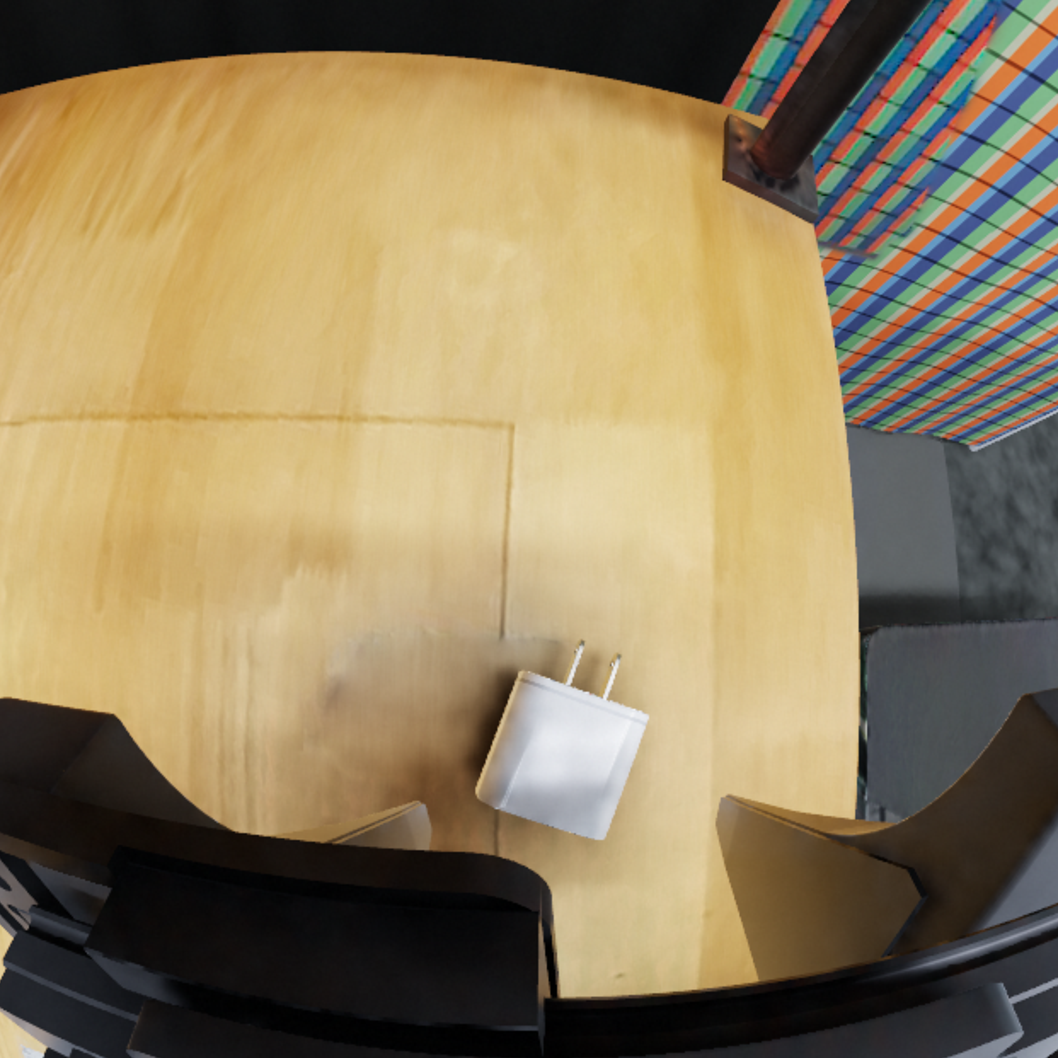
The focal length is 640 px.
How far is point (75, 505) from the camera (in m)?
0.187
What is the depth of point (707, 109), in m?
0.288
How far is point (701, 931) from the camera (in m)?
0.203
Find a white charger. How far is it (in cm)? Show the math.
Position in the image: (532, 769)
Opposite edges: (504, 711), (633, 759)
Span in the image = √((633 − 504)² + (759 − 711)²) = 138 px
Actual span ≈ 4.2 cm
Depth = focal length × actual span / span in the image = 640 × 4.2 / 138 = 19.5 cm
